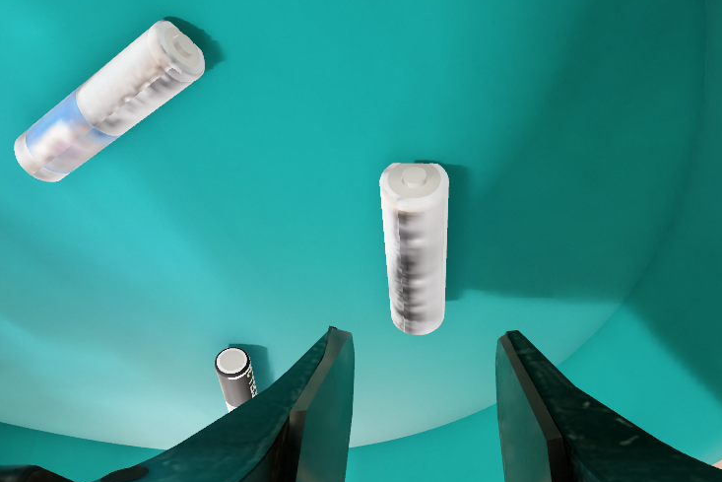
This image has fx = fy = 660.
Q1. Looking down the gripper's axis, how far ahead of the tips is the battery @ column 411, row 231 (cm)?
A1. 1.3

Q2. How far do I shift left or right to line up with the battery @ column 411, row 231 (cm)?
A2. left by 0.2

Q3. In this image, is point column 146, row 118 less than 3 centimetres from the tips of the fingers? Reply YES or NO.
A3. NO.

